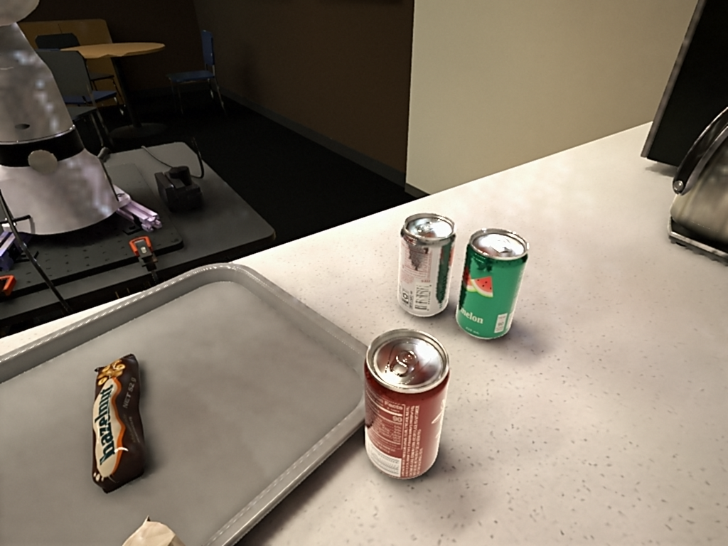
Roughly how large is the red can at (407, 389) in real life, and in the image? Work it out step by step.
True span ≈ 11.1 cm
Edges: (407, 328), (407, 478)
Span in pixels = 478 − 328 = 150 px
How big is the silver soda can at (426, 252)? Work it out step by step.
True span ≈ 11.3 cm
Edges: (423, 316), (429, 212)
Span in pixels = √((429 − 423)² + (316 − 212)²) = 104 px
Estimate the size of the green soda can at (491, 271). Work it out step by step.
True span ≈ 11.2 cm
Edges: (475, 336), (503, 229)
Span in pixels = √((503 − 475)² + (336 − 229)²) = 111 px
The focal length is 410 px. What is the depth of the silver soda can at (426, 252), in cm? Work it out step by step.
Depth = focal length × true span ÷ span in pixels = 410 × 11.3 ÷ 104 = 44.5 cm
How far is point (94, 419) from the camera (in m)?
0.32
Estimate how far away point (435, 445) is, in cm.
29.4
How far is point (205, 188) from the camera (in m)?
0.89
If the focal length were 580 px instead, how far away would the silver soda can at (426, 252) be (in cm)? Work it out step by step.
Depth = focal length × true span ÷ span in pixels = 580 × 11.3 ÷ 104 = 63.0 cm
